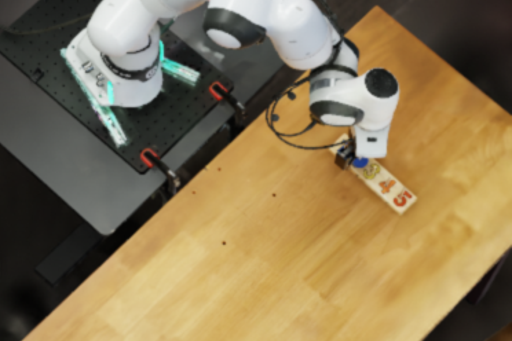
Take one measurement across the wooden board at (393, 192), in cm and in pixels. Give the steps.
True size ≈ 13.2 cm
Edges: (364, 166), (409, 207)
Size in the image = √((409 − 364)² + (207 − 166)²) = 61 px
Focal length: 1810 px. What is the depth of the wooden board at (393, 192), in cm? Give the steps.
Depth = focal length × true size / size in the image = 1810 × 13.2 / 61 = 391.7 cm
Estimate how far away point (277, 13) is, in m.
3.373
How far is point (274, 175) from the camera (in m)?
3.942
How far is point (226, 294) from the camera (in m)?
3.823
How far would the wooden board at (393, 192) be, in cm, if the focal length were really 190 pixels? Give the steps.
Depth = focal length × true size / size in the image = 190 × 13.2 / 61 = 41.1 cm
